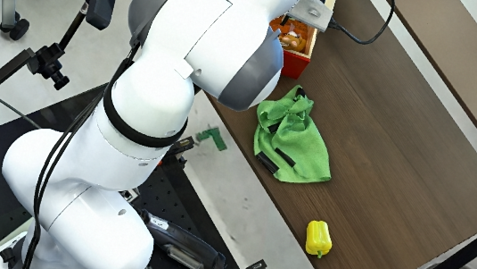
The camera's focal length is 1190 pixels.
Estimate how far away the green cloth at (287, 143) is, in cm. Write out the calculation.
Physical span ≈ 16.6 cm
Opposite edges: (276, 101), (299, 183)
Apparent span = √((299 - 276)² + (183 - 101)²) = 85 px
Depth = focal length · physical span / apparent span = 1190 · 16.6 / 85 = 232.4 cm
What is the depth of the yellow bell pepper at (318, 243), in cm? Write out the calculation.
Physical span ≈ 6.8 cm
Opposite edges: (318, 221), (318, 258)
Apparent span = 258 - 221 = 37 px
Depth = focal length · physical span / apparent span = 1190 · 6.8 / 37 = 218.7 cm
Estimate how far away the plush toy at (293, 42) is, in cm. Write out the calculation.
Physical span ≈ 4.8 cm
Opposite edges: (284, 33), (301, 50)
Apparent span = √((301 - 284)² + (50 - 33)²) = 24 px
Depth = focal length · physical span / apparent span = 1190 · 4.8 / 24 = 238.0 cm
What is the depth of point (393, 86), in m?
2.46
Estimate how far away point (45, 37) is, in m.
3.08
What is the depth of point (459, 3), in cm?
245.4
